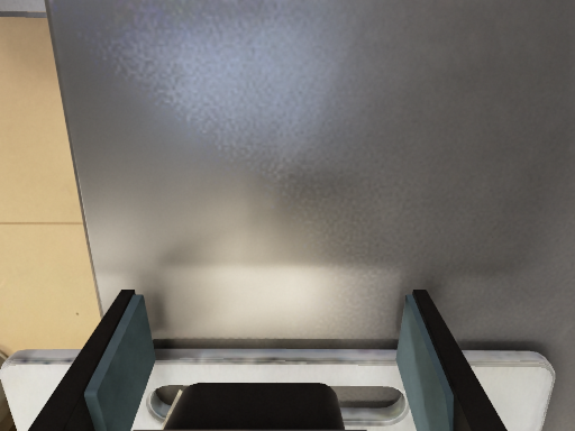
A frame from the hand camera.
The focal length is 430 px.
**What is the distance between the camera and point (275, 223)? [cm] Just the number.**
14.2

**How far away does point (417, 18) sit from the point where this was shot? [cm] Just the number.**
11.9

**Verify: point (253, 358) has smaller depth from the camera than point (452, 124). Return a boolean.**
false

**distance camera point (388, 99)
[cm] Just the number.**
12.7

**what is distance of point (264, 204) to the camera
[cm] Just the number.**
13.9

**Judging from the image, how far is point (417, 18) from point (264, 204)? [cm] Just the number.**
7.0

